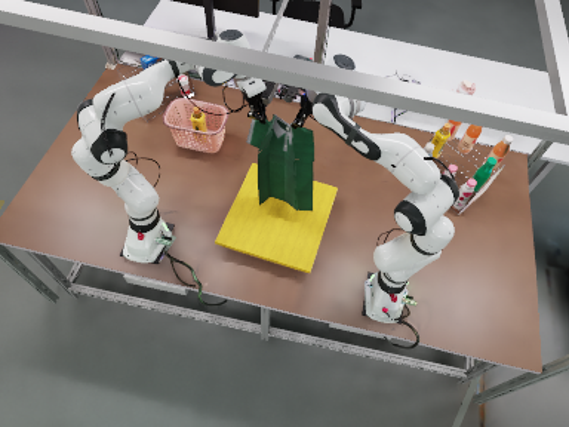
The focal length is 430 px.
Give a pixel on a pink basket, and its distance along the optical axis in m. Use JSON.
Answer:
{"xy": [188, 141], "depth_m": 2.145}

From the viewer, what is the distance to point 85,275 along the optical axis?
2600 millimetres

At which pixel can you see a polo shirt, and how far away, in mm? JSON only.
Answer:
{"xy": [279, 180], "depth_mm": 1866}

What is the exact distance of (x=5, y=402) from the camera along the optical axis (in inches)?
87.58

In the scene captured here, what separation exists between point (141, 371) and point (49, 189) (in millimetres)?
1036

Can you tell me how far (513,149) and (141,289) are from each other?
2257 millimetres

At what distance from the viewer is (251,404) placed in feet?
7.391

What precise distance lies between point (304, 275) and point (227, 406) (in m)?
0.903

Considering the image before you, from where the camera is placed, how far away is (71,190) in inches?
80.76

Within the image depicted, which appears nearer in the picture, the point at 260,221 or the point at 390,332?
the point at 390,332

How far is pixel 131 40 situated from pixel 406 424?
7.242 feet

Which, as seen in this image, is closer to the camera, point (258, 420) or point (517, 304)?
point (517, 304)

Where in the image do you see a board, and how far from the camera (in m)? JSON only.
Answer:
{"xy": [264, 240], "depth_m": 1.868}

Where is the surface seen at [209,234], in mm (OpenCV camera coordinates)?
(-334, 96, 1955)

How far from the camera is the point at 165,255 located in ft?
6.209

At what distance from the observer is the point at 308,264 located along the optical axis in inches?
71.50

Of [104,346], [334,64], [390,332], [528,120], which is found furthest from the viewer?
[104,346]

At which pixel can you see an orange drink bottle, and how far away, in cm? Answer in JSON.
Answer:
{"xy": [464, 143], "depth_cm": 199.8}

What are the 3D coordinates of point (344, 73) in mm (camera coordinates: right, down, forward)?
(107, -249, 763)

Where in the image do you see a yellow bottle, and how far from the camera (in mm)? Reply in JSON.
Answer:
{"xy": [439, 141], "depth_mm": 2019}

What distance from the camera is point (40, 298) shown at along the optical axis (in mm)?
2514

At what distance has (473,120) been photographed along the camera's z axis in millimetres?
744
